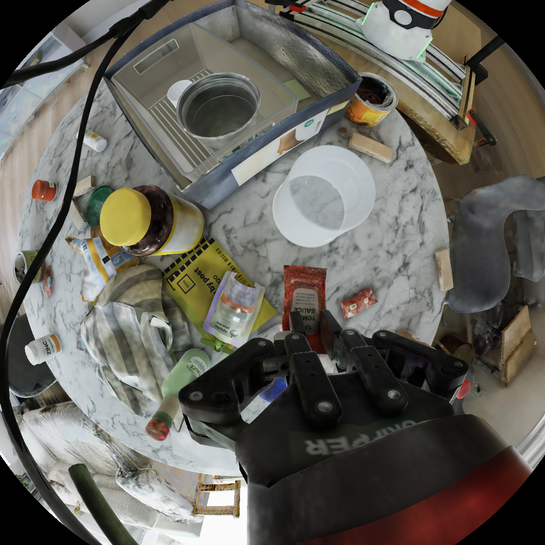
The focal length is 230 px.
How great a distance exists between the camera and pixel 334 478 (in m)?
0.03

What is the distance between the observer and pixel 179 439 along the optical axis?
36.5 cm

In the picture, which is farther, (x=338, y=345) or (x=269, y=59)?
(x=269, y=59)

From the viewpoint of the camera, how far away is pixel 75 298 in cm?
34.6

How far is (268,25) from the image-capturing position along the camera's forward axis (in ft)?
0.70

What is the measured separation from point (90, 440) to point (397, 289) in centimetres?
180.5

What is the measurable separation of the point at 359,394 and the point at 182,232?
0.24m

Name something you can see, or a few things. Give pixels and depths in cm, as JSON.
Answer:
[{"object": "translucent plastic container", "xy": [319, 180], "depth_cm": 19.3}, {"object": "chair", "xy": [484, 221], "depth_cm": 61.5}, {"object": "yellow envelope", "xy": [175, 295], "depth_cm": 34.3}, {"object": "striped cloth", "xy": [115, 340], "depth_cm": 30.4}]

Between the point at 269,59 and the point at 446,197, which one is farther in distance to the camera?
the point at 446,197

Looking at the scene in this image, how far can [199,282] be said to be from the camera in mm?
340

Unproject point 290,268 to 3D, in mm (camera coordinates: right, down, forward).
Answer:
(15, -3, 182)

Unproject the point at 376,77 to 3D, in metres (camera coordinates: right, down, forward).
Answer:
(0.171, -0.321, 0.245)

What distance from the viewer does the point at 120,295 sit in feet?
0.91

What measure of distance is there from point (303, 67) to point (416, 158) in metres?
0.26

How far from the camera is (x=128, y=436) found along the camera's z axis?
1.267ft

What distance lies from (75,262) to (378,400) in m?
0.52

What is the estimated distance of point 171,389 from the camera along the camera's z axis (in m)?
0.24

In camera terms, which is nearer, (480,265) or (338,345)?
(338,345)
